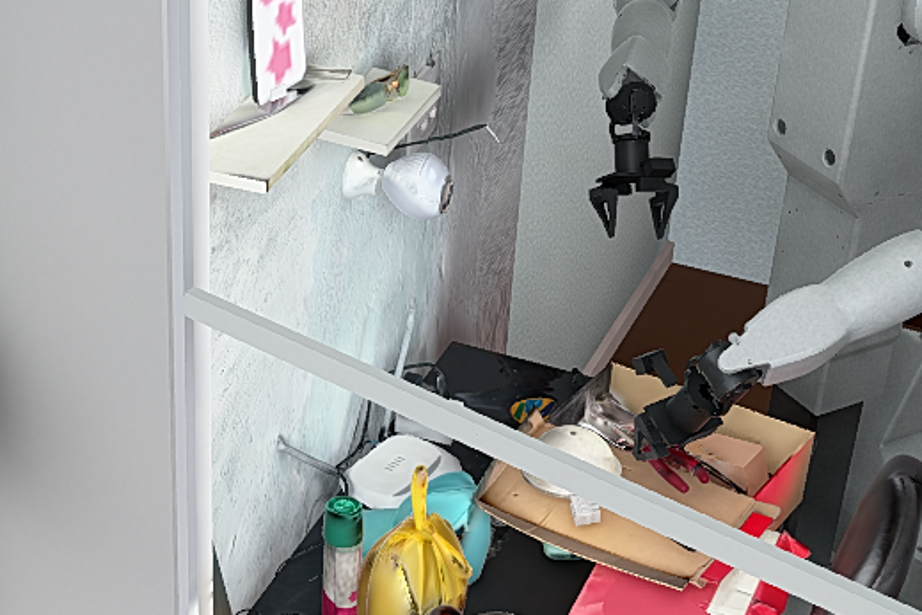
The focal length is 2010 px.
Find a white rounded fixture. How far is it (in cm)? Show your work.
Location: (413, 175)
Opposite edges: (382, 186), (453, 186)
Apparent span = 453 - 382 = 71 px
Real span ≈ 10.1 cm
Distance = focal length × real span / apparent span = 2010 × 10.1 / 71 = 285.9 cm
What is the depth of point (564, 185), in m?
4.018
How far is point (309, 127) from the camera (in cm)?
239.7
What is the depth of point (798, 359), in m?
2.610
